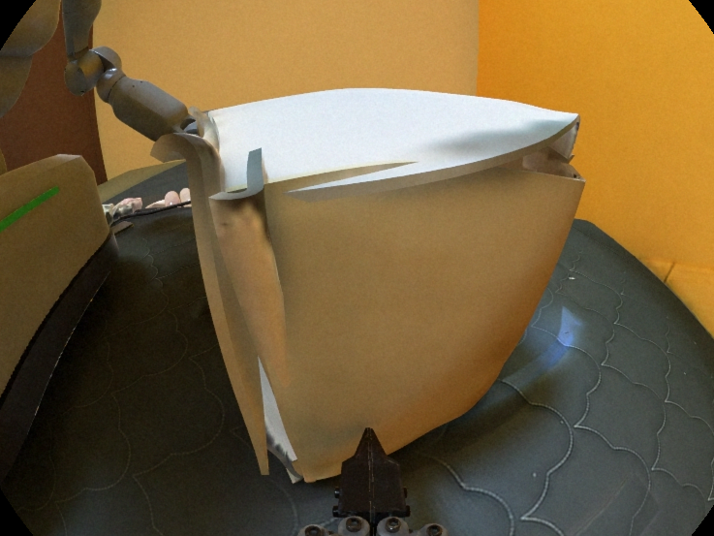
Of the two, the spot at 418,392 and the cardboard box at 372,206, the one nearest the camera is the cardboard box at 372,206.
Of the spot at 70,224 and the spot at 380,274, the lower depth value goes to the spot at 380,274.
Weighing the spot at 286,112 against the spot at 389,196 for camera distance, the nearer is the spot at 389,196.
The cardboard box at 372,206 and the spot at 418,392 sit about 10.4 cm from each other.
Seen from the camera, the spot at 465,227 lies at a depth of 8.9 cm.
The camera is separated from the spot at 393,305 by 9.1 cm.
